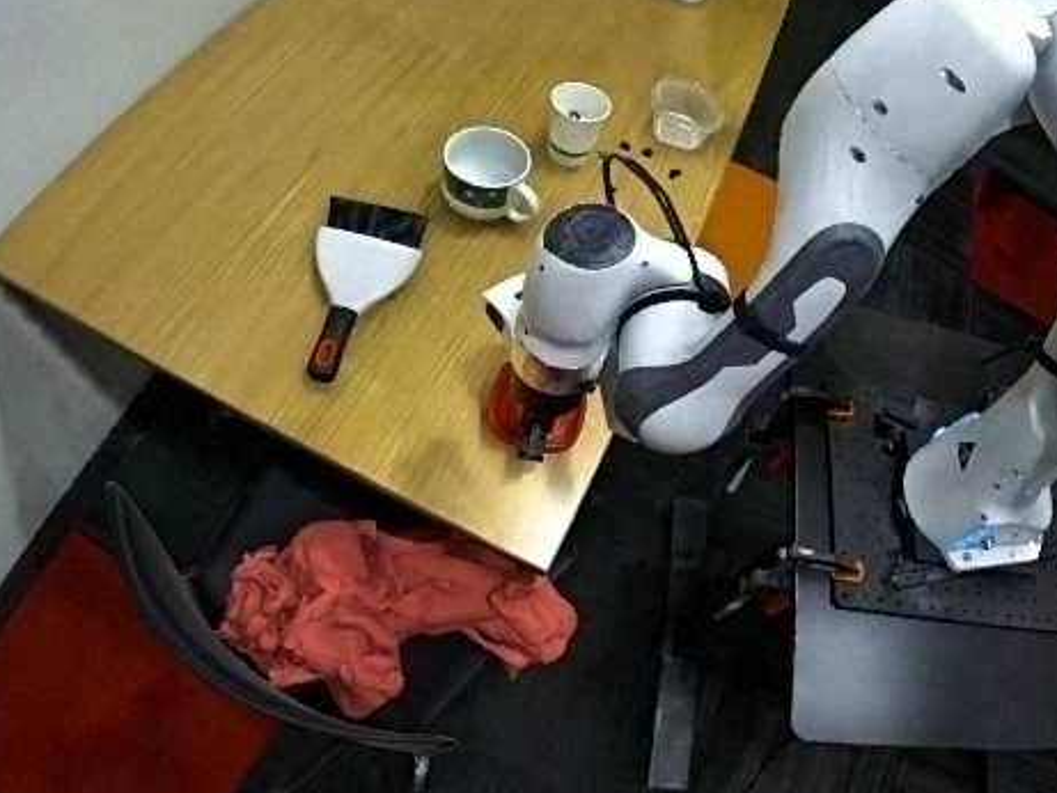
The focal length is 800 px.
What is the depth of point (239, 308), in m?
1.006
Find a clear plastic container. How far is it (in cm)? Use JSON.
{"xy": [686, 129], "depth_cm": 115.6}
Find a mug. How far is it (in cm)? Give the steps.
Position in the image: (496, 173)
Edge pixels: (443, 174), (526, 174)
Size in the image = 526 - 443 = 83 px
True size ≈ 11.2 cm
Depth = focal length · true size / size in the image = 800 · 11.2 / 83 = 108.0 cm
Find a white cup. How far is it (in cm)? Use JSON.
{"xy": [578, 140], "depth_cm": 112.1}
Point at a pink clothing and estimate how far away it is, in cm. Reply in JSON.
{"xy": [349, 606], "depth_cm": 95.4}
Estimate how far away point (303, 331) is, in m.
0.996
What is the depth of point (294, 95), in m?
1.219
